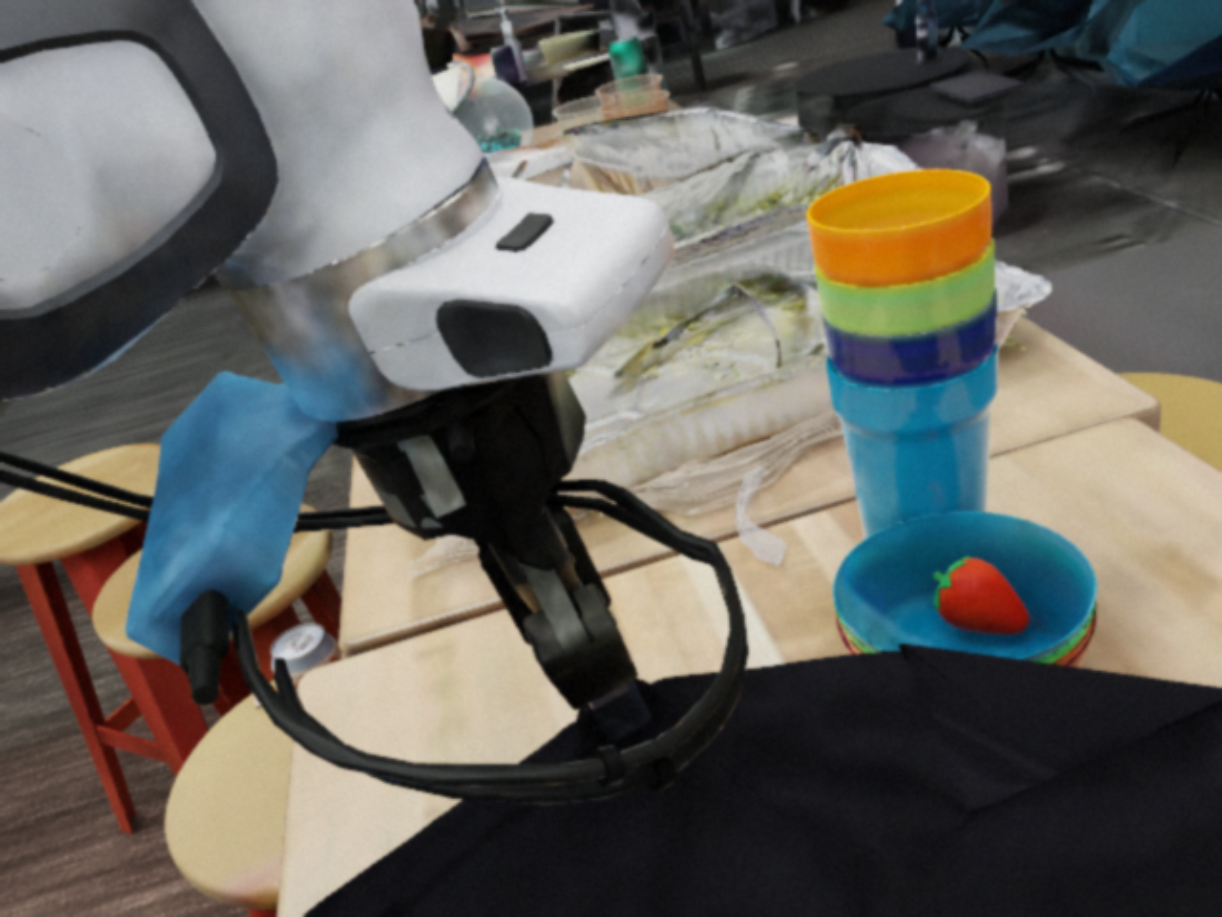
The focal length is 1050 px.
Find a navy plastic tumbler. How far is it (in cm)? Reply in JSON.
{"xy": [892, 354], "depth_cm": 51.5}
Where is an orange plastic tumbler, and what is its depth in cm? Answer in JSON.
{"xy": [865, 220], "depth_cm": 56.4}
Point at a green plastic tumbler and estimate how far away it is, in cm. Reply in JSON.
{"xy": [884, 312], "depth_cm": 50.5}
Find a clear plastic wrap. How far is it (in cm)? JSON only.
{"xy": [703, 484], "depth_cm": 74.5}
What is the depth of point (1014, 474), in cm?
69.7
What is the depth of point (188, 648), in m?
0.255
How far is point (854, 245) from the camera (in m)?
0.494
